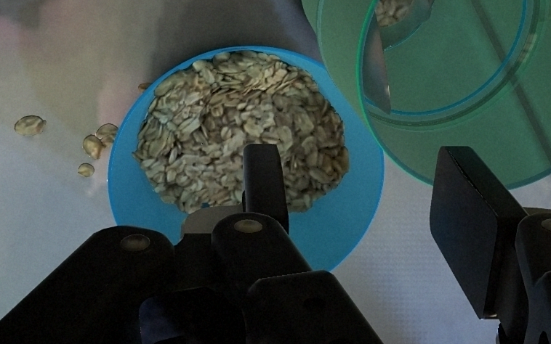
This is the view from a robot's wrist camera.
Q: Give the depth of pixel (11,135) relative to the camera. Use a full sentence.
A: From the viewpoint of this photo, pixel (11,135) is 0.353 meters away.
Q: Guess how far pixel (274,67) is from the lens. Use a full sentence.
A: Pixel (274,67) sits 0.334 meters from the camera.
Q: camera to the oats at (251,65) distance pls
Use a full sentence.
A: From where the picture was taken, the oats at (251,65) is about 0.331 meters away.
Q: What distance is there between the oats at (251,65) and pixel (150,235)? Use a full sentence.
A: The distance from the oats at (251,65) to pixel (150,235) is 0.218 meters.
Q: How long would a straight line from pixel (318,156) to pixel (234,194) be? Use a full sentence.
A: Measured point to point, pixel (318,156) and pixel (234,194) are 0.045 meters apart.
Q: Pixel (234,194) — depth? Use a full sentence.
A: The depth of pixel (234,194) is 0.368 meters.
